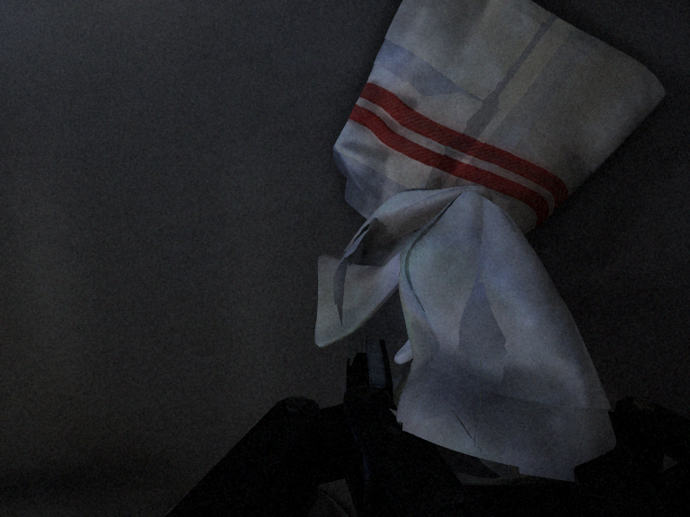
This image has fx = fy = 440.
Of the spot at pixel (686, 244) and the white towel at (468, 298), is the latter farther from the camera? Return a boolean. false
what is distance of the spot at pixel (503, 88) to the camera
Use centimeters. 21.3 centimeters
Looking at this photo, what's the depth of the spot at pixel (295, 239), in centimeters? 27.0 centimeters
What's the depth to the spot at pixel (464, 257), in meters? 0.091 meters
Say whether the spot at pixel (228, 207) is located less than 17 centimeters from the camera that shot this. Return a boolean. false
